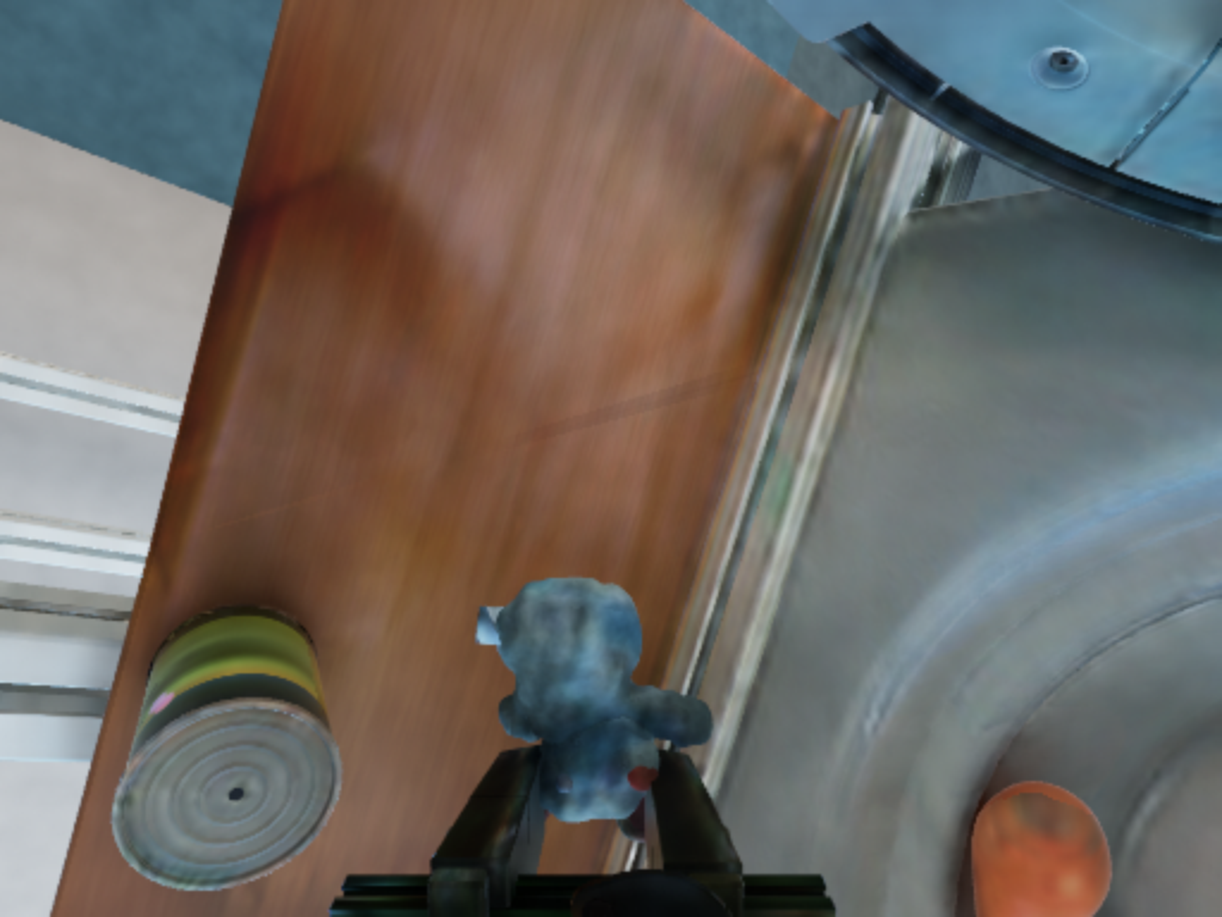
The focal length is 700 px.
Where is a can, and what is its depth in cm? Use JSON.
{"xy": [196, 751], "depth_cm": 14.3}
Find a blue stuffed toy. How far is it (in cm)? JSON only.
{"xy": [557, 660], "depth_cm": 16.5}
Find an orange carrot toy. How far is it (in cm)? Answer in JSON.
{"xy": [1041, 860], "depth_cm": 17.8}
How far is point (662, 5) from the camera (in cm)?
22.1
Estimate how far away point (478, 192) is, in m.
0.205
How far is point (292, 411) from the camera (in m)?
0.192
